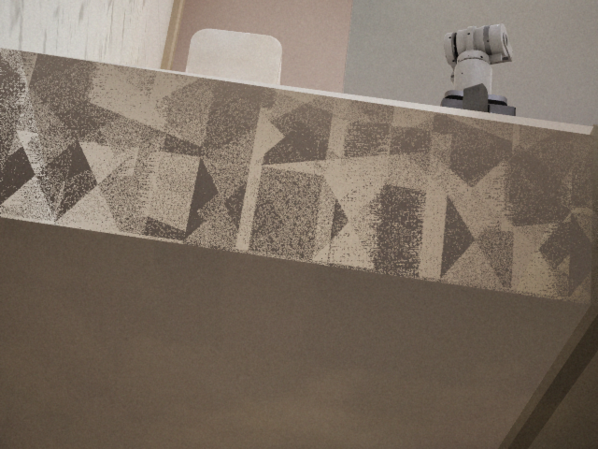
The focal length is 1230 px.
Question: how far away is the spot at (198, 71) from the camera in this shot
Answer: 327 cm from the camera.

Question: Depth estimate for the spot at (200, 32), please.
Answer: The depth is 333 cm.

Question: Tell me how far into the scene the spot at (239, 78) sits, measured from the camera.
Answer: About 327 cm from the camera.

